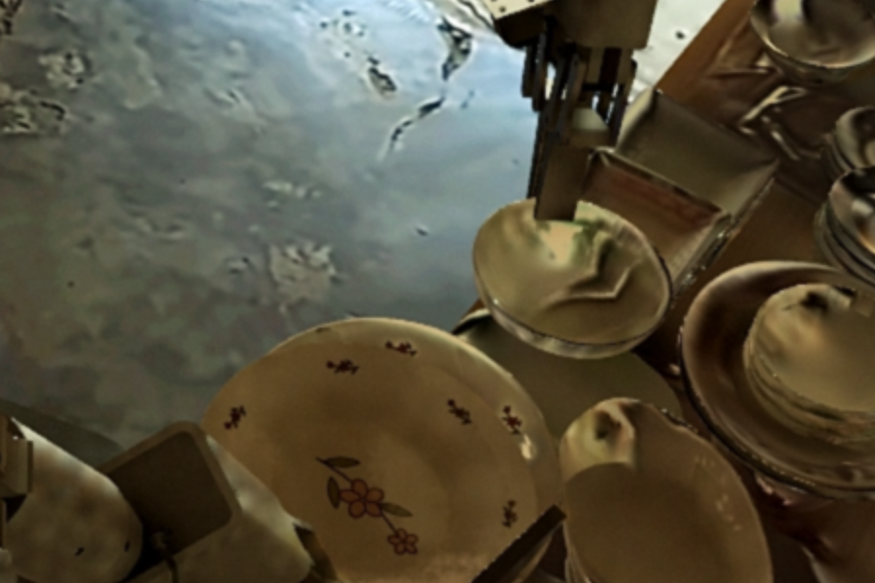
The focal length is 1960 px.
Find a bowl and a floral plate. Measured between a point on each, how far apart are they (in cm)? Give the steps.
Bowl: pixel (556, 273), depth: about 111.7 cm
Floral plate: pixel (501, 381), depth: about 114.7 cm
Gap across the image: about 6.8 cm
Depth gap = 114.7 - 111.7 = 3.0 cm
Straight-line distance = sqrt(gap across the image^2 + depth gap^2) = sqrt(6.8^2 + 3.0^2) = 7.4 cm
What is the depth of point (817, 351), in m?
1.277
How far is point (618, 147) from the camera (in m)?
1.410
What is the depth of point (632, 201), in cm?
135.3
